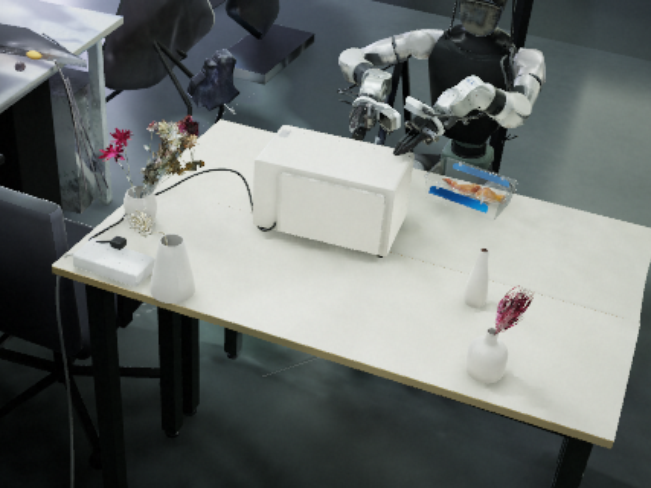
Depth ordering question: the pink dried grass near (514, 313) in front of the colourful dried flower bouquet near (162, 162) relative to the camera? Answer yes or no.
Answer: Yes.
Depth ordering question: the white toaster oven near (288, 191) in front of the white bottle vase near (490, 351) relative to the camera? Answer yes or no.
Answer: No.
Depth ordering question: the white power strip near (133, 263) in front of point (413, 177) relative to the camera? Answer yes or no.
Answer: Yes.
